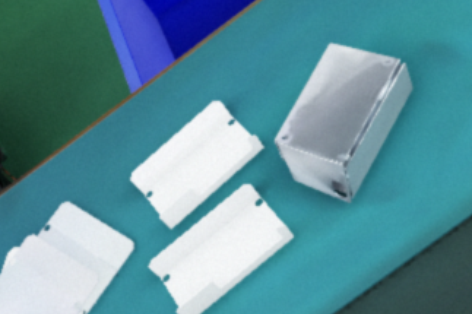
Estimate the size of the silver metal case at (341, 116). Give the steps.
Physical size ≈ 11.1 cm
Endpoints: (305, 184), (376, 54)
Size in the image = √((376 − 305)² + (184 − 54)²) = 148 px
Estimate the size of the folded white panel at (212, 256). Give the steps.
Physical size ≈ 9.9 cm
Endpoints: (169, 292), (271, 209)
Size in the image = √((271 − 169)² + (292 − 209)²) = 132 px
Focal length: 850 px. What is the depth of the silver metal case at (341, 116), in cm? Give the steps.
Depth = focal length × physical size ÷ size in the image = 850 × 11.1 ÷ 148 = 63.8 cm
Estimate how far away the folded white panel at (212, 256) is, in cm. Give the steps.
Depth = focal length × physical size ÷ size in the image = 850 × 9.9 ÷ 132 = 63.8 cm
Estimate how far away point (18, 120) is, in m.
2.09
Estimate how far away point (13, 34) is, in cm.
233.6
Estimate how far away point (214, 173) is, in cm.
69.1
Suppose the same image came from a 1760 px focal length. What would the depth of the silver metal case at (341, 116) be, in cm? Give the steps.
Depth = focal length × physical size ÷ size in the image = 1760 × 11.1 ÷ 148 = 132.0 cm
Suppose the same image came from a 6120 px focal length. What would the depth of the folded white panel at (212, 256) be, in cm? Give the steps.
Depth = focal length × physical size ÷ size in the image = 6120 × 9.9 ÷ 132 = 459.0 cm
